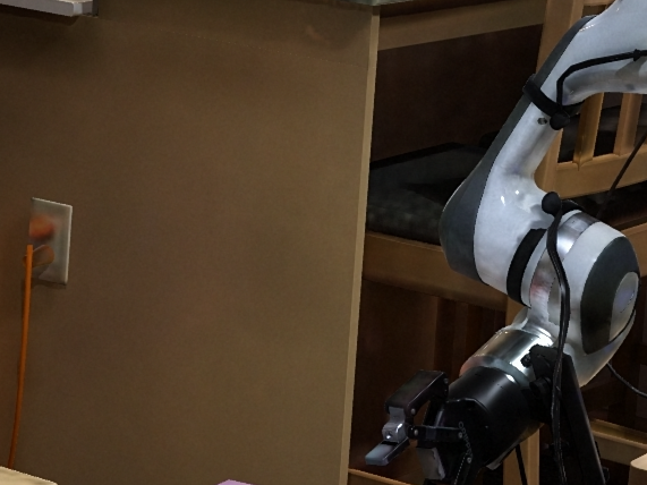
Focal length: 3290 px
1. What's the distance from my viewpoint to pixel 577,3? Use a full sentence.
The z-distance from the camera to pixel 577,3 is 4.3 metres.
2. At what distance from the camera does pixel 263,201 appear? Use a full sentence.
The camera is separated from pixel 263,201 by 4.5 metres.
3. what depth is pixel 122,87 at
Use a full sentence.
From the lens, pixel 122,87 is about 4.6 metres away.
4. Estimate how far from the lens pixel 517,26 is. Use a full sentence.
Pixel 517,26 is at a depth of 4.7 metres.
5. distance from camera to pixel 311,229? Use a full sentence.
Pixel 311,229 is at a depth of 4.5 metres.
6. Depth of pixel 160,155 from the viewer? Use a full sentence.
In camera coordinates, pixel 160,155 has a depth of 4.6 metres.
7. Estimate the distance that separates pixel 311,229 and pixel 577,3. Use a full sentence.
From pixel 311,229 to pixel 577,3 it is 0.5 metres.
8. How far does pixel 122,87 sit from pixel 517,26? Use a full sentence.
Between pixel 517,26 and pixel 122,87, the distance is 0.6 metres.
